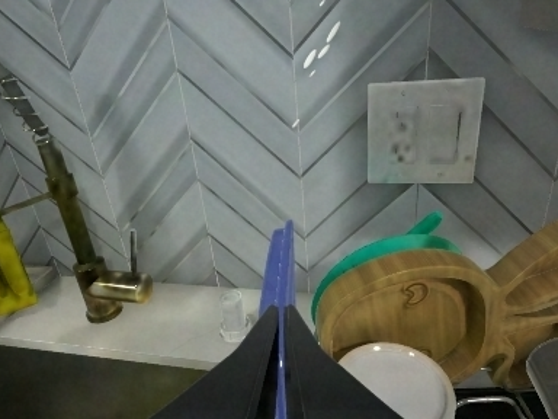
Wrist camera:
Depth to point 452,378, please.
Depth: 34.2 centimeters.
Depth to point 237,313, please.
Depth: 52.1 centimeters.
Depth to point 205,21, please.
Depth: 46.3 centimeters.
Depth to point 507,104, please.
Depth: 43.1 centimeters.
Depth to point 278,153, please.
Depth: 51.6 centimeters.
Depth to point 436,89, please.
Depth: 43.5 centimeters.
